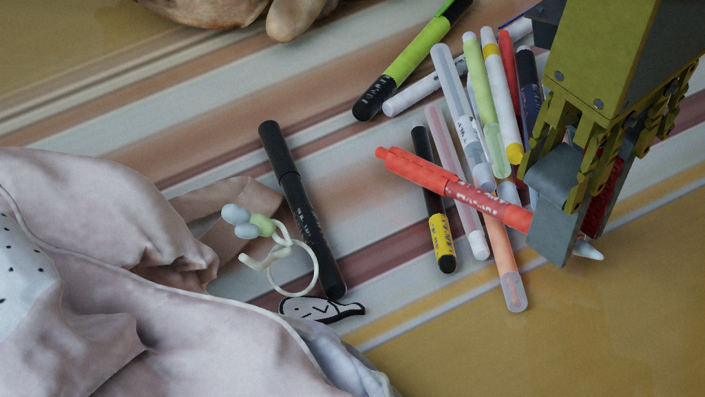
the keychain charm at <252, 225>–the light green pen at <486, 114> distance (feet)	0.6
estimated depth of the clear grey pen at <460, 115> (feet)	4.3
the red click pen at <432, 182> camera distance (feet)	4.2
